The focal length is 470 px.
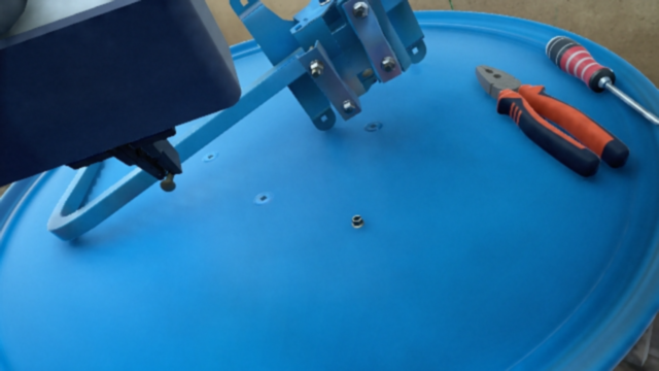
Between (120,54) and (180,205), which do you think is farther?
(180,205)

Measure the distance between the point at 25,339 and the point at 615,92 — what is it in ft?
1.838

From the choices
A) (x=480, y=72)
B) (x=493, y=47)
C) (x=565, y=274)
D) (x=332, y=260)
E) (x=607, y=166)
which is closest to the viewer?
(x=565, y=274)

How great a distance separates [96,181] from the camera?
0.548m

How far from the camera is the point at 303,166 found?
446mm

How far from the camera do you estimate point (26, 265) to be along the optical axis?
469 mm

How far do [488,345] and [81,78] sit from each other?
0.845ft

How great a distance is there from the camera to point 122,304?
374mm

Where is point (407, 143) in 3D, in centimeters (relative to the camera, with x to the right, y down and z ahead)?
(7.2, -3.9, 43.3)

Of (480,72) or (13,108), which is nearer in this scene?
(13,108)

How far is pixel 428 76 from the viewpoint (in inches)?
20.95

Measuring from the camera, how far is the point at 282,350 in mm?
304

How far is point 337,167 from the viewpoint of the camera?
0.430 meters

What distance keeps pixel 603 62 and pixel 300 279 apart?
1.267 feet

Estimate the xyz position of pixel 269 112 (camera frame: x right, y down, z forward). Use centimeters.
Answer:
(-7.2, -8.7, 55.7)

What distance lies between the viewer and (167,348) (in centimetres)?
33.0

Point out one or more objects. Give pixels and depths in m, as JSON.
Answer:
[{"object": "metal mounting bracket", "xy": [340, 60], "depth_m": 0.391}]

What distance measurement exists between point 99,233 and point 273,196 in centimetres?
18.3
